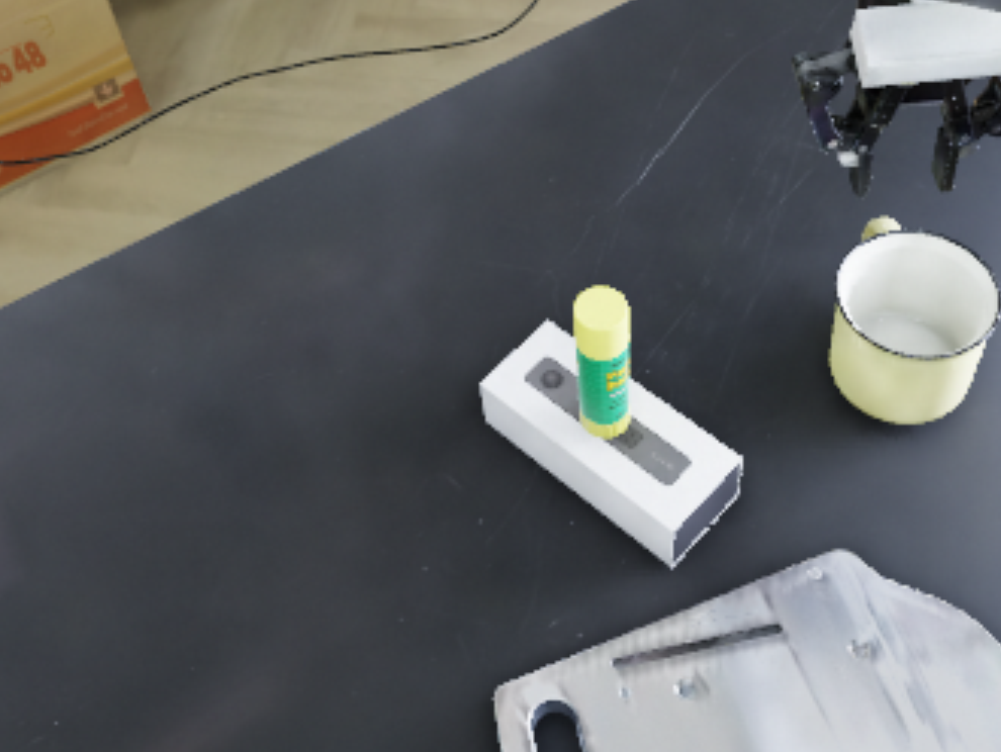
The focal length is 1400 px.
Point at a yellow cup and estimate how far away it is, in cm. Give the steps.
Position in the image: (917, 322)
Edge pixels: (863, 412), (946, 236)
Size in pixels = √((946 − 863)² + (412 − 236)²) = 195 px
True size ≈ 12.0 cm
Distance = focal length × true size ÷ size in pixels = 1400 × 12.0 ÷ 195 = 86.2 cm
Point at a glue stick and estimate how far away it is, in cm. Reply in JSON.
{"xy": [593, 374], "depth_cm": 79.0}
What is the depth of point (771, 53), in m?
1.098
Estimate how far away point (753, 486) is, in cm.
85.9
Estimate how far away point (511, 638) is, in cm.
81.4
